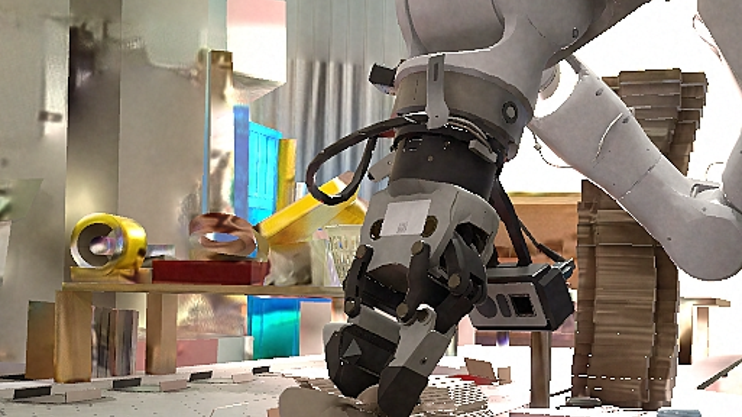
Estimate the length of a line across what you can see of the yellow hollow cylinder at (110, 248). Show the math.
True span ≈ 13.9 cm
Endpoints: (70, 248), (147, 248)
Span in the image = 147 − 70 = 77 px
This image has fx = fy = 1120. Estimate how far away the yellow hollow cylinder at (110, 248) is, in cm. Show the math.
Distance = focal length × true span / span in the image = 1120 × 13.9 / 77 = 202.2 cm
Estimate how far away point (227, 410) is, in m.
1.244
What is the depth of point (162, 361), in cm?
222.5
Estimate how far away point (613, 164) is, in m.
1.403
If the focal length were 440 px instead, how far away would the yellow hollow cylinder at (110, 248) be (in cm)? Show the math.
Distance = focal length × true span / span in the image = 440 × 13.9 / 77 = 79.4 cm
